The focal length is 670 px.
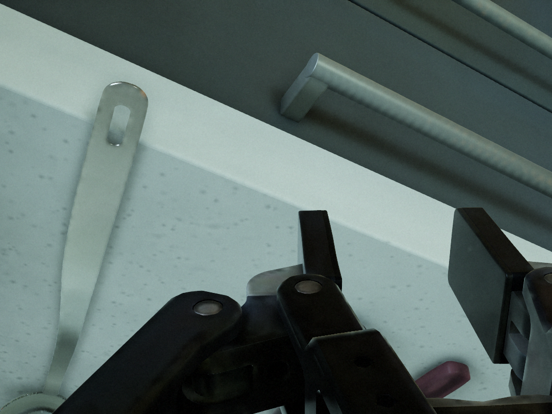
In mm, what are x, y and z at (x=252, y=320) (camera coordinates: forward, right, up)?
(124, -4, -21)

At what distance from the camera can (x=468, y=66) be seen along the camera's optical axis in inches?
18.63

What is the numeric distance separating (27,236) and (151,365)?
216 mm

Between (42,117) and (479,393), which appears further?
(479,393)

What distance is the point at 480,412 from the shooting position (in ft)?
0.31

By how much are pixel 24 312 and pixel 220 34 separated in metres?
0.17

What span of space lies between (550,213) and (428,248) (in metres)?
0.15

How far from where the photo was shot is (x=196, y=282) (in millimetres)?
320

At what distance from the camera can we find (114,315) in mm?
347

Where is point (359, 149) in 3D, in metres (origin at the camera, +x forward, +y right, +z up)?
(0.347, 0.043, 0.030)

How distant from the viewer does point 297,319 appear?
11.4 cm

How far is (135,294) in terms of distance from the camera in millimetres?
330

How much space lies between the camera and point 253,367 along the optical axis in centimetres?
11.9

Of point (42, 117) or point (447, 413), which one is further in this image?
point (42, 117)

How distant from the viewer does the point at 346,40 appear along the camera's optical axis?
40.4 cm

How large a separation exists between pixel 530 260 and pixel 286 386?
24.9 centimetres

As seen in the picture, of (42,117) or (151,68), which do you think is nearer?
(42,117)
